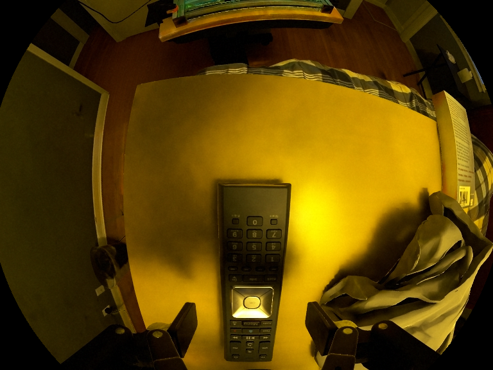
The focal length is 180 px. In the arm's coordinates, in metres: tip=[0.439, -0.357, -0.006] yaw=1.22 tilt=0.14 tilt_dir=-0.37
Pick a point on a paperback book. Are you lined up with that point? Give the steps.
Paperback book: pixel (447, 175)
Where the gripper would land: (250, 299)
Offset right in the picture: about 0.275 m
Offset up in the picture: about 0.103 m
Picture right, in the arm's axes = (cos(yaw), sin(yaw)) = (cos(1.22), sin(1.22)) = (0.344, 0.939)
Picture up, in the arm's axes = (-sin(yaw), cos(yaw)) = (-0.939, 0.344)
Move = offset right * picture right + offset up * picture up = 0.275 * (0.344, 0.939) + 0.103 * (-0.939, 0.344) = (-0.002, 0.294) m
New position = tip + move = (0.439, -0.357) + (-0.002, 0.294) = (0.437, -0.063) m
Length of the move = sqrt((-0.002)^2 + 0.294^2) = 0.294 m
Lined up (within 0.02 m)? 0.294 >= 0.02, so no
